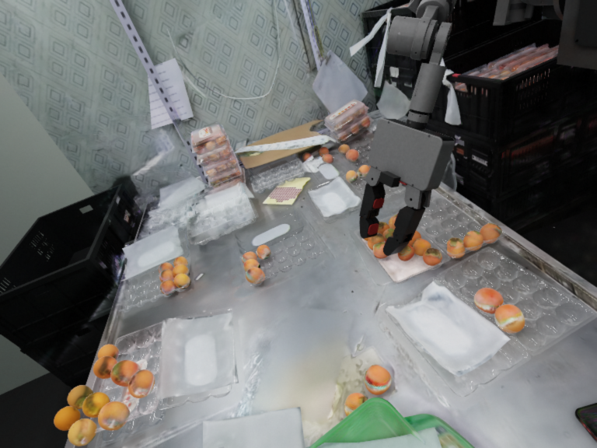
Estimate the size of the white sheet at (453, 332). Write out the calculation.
Real size ~ 18.4 cm
Edges: (414, 298), (486, 361)
Size in pixels = sqrt((486 - 414)**2 + (361 - 298)**2) = 96 px
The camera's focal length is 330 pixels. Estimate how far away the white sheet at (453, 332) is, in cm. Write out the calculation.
Depth = focal length * real size / size in pixels = 330 * 18.4 / 96 = 63.2 cm
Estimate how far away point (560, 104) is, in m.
1.09
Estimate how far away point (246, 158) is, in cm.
147.8
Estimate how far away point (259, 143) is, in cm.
158.3
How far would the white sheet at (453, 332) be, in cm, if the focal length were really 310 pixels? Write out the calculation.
Depth = focal length * real size / size in pixels = 310 * 18.4 / 96 = 59.4 cm
